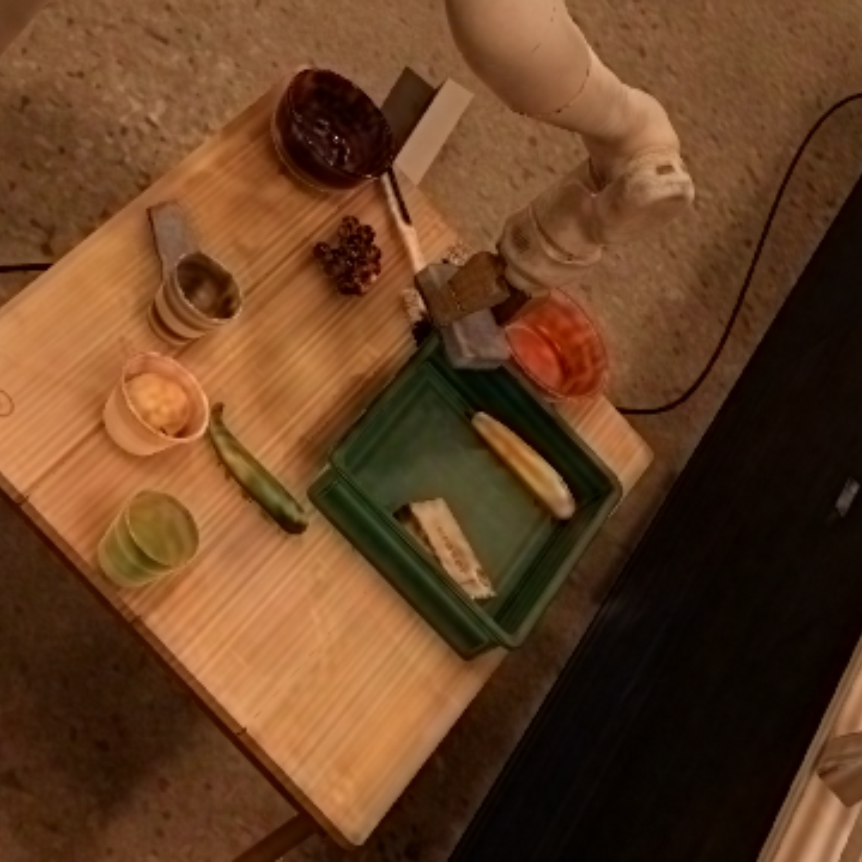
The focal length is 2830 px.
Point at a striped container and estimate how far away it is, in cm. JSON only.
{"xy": [214, 300], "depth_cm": 277.8}
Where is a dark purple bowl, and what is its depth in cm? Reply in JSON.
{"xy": [355, 147], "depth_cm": 309.8}
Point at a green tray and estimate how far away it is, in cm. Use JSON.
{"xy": [384, 475], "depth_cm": 288.0}
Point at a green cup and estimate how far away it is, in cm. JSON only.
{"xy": [149, 513], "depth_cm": 257.0}
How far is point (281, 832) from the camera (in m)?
2.650
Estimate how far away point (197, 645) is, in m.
2.586
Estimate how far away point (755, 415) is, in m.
3.975
